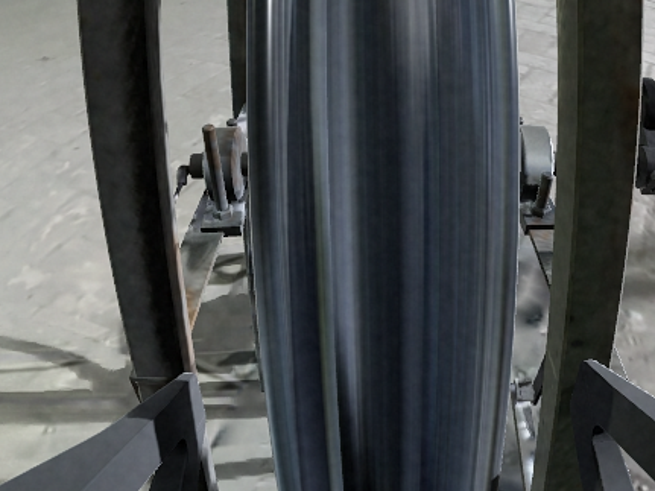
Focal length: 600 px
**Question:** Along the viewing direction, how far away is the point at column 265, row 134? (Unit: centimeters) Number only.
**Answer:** 8.6

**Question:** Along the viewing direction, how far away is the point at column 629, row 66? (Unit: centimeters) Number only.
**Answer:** 19.3

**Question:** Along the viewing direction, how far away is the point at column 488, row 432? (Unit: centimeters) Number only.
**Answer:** 9.4

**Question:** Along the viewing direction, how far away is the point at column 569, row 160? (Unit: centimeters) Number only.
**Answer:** 22.2

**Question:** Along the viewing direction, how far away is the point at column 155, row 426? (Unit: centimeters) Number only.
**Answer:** 10.1

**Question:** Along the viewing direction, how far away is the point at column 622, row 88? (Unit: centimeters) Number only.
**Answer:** 19.8

